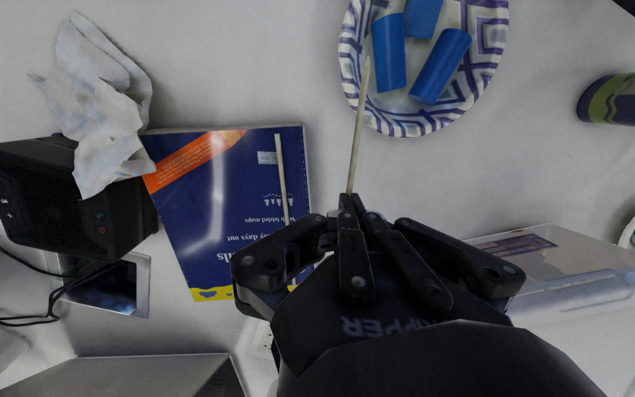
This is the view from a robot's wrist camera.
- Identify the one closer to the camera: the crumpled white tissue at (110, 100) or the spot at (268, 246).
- the spot at (268, 246)
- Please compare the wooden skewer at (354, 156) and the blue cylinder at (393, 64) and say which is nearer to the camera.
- the wooden skewer
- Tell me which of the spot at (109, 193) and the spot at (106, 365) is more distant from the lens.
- the spot at (106, 365)
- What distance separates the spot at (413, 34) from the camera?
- ~20.1cm
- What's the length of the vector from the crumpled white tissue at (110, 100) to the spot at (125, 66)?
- ~5.3cm
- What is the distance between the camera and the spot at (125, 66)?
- ~22.0cm
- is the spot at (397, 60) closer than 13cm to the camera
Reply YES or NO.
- NO
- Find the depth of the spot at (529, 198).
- ~29.1cm
